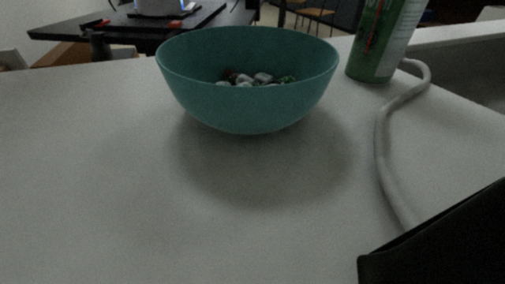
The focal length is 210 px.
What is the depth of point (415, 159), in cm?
18.3
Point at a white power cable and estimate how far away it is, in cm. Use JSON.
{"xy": [380, 166], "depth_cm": 16.0}
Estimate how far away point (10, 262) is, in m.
0.117
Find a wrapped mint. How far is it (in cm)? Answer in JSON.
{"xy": [235, 78], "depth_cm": 26.2}
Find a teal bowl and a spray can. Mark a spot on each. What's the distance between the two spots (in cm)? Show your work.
Teal bowl: pixel (215, 50), depth ≈ 26.8 cm
Spray can: pixel (371, 44), depth ≈ 26.5 cm
Offset in the image plane ≈ 20.0 cm
Depth offset = 26.8 - 26.5 = 0.3 cm
Total distance = √(offset in the image plane² + depth offset²) = √(20.0² + 0.3²) = 20.0 cm
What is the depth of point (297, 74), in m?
0.259
